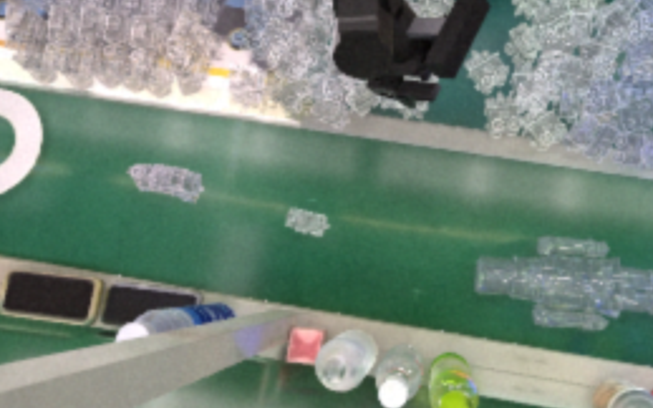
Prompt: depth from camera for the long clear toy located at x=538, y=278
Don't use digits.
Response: six hundred fifty-six millimetres

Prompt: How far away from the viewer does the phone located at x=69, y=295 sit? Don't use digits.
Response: eight hundred seventy-eight millimetres

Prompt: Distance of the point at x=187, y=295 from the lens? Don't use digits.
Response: eight hundred thirty-five millimetres

